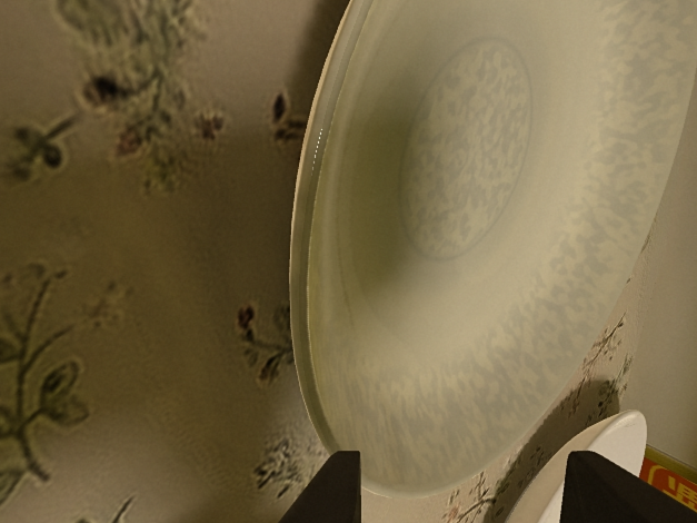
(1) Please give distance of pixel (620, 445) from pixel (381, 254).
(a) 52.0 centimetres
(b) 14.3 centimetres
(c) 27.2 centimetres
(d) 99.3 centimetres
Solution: c
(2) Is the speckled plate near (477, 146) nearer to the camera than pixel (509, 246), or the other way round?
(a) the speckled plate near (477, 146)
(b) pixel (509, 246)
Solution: a
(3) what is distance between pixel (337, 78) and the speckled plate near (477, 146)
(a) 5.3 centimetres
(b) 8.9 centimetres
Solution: b
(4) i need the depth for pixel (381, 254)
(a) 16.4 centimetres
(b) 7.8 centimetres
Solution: a
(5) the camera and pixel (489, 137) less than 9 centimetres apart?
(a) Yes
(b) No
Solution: b
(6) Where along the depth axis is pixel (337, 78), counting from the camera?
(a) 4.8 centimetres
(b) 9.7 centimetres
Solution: b
